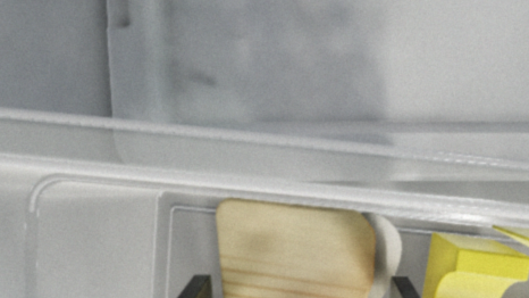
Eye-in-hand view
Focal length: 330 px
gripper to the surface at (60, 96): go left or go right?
Should be left.
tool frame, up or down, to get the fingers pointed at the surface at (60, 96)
It's up.
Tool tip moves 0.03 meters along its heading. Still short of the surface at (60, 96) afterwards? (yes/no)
No.
